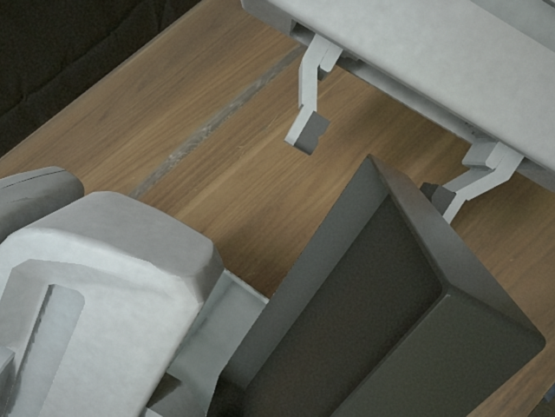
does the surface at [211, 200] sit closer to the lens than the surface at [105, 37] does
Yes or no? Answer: yes
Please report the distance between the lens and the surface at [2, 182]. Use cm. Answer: roughly 13.8 cm
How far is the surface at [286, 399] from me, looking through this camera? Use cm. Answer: roughly 15.9 cm
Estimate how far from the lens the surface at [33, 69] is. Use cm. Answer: roughly 56.5 cm
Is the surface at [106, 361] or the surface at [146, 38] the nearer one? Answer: the surface at [106, 361]
